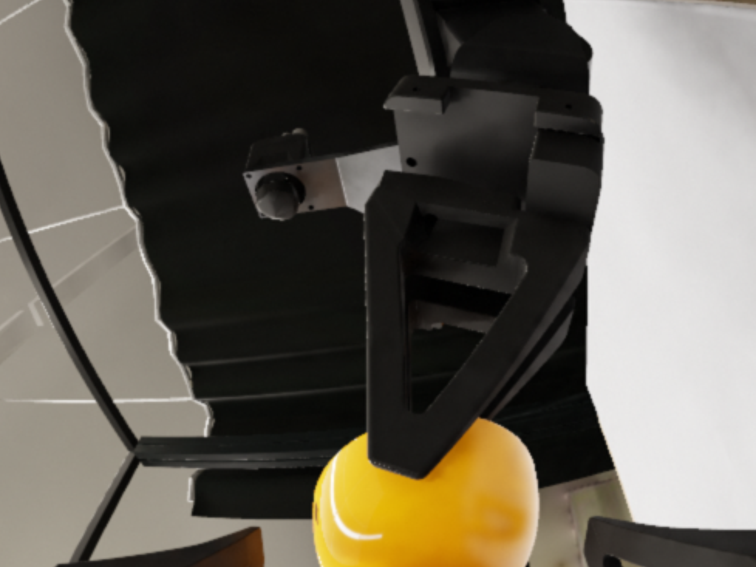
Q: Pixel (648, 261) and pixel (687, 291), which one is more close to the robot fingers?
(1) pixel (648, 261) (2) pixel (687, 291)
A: 2
